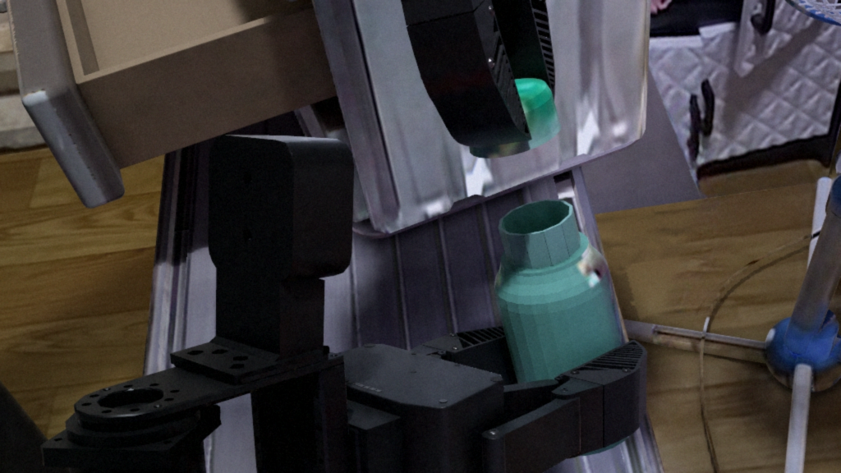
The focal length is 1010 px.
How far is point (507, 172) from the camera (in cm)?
78.9
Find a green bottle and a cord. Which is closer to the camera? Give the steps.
Green bottle: at (567, 319), depth ≈ 44.2 cm
Cord: at (734, 276), depth ≈ 143.7 cm
Compare the depths: 44.2 < 143.7
Closer to the camera: green bottle
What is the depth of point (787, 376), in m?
1.33
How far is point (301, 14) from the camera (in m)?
0.67
